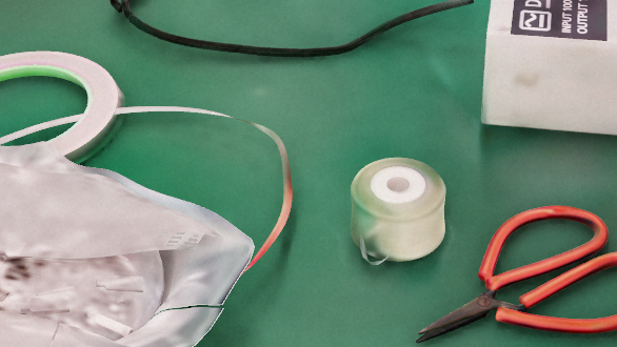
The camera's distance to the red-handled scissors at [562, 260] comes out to 59 centimeters.
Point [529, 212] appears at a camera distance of 62 centimeters.
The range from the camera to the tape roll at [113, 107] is 69 centimeters.
